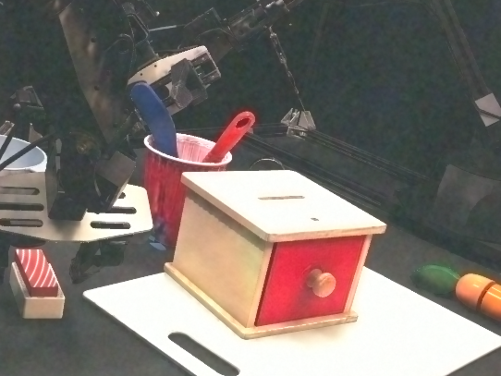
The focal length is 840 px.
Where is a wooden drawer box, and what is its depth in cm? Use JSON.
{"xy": [262, 266], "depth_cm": 76.2}
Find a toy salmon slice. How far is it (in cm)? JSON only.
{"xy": [39, 279], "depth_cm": 75.1}
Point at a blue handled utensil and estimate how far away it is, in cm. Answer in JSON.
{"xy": [165, 130], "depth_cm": 94.9}
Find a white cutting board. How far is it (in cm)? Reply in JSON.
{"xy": [300, 375], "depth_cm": 74.2}
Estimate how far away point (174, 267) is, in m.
0.879
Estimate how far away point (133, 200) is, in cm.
72.1
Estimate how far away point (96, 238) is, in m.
0.687
